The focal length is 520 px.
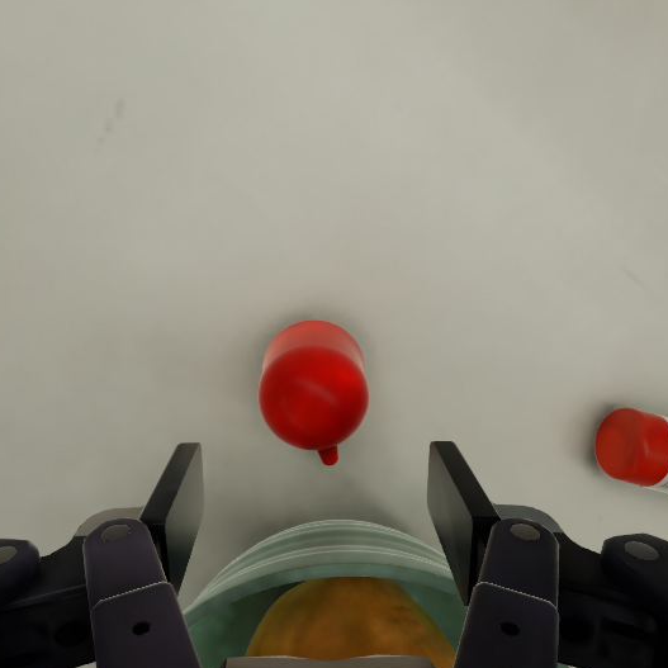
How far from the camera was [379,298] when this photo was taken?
229 mm

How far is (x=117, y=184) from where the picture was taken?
212 millimetres

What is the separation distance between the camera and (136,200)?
214 millimetres

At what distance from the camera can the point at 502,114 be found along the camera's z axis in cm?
21.4

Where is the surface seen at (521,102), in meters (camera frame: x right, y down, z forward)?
(0.076, -0.095, 0.213)

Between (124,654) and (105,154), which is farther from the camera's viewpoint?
(105,154)

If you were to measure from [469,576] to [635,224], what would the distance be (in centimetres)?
18.2

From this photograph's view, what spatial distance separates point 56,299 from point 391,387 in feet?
0.506

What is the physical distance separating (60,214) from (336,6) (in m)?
0.142

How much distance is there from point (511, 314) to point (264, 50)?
6.01 inches

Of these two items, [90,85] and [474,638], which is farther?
[90,85]

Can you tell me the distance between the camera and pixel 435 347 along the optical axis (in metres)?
0.236

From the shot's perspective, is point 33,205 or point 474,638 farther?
point 33,205

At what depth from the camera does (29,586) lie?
89 mm

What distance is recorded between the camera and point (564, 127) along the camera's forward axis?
8.51 inches

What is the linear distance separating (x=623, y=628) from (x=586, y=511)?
18.5 cm

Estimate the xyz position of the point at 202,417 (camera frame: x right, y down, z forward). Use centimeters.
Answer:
(-6.1, 3.9, 23.8)

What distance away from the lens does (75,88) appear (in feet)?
0.665

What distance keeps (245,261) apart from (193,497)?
4.64 inches

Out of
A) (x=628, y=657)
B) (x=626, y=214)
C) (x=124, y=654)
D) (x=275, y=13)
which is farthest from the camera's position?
(x=626, y=214)

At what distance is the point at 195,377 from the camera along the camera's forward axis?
234 millimetres

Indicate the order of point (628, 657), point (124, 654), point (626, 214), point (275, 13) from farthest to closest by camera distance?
point (626, 214) → point (275, 13) → point (628, 657) → point (124, 654)

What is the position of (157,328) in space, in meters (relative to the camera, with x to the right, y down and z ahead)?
(-0.079, -0.002, 0.228)
